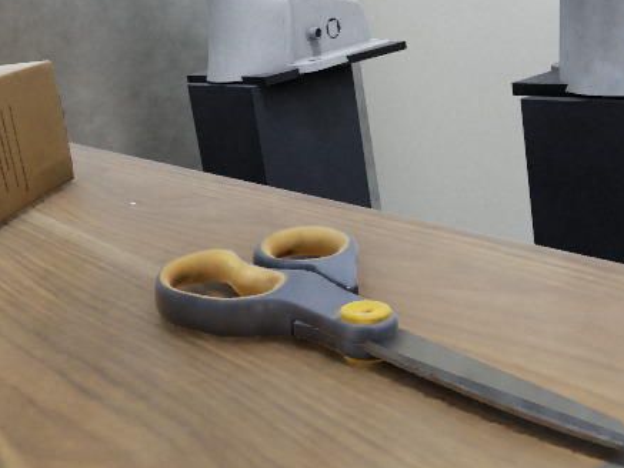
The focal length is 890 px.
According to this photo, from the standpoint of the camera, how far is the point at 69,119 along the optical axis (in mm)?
1409

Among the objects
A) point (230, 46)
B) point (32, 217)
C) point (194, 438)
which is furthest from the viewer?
point (230, 46)

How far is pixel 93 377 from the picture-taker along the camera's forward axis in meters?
0.304

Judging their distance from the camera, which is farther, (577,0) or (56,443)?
(577,0)

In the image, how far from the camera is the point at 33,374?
0.313 metres

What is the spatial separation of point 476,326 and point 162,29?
1274 millimetres

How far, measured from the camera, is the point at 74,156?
706 mm

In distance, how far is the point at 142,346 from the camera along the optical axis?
32.4cm

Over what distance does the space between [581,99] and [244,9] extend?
445mm

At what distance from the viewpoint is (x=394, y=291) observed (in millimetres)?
340

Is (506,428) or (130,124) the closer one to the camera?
(506,428)

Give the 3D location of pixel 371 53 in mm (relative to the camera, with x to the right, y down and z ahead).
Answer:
(68, -207, 1018)

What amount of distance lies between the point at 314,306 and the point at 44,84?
1.156 feet

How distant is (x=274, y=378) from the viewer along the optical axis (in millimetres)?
285

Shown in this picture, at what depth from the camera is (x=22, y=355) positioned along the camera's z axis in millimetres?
330

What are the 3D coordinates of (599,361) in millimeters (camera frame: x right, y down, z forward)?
(82, 36, 269)

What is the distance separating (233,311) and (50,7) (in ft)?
3.877

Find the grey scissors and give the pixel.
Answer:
(296, 296)
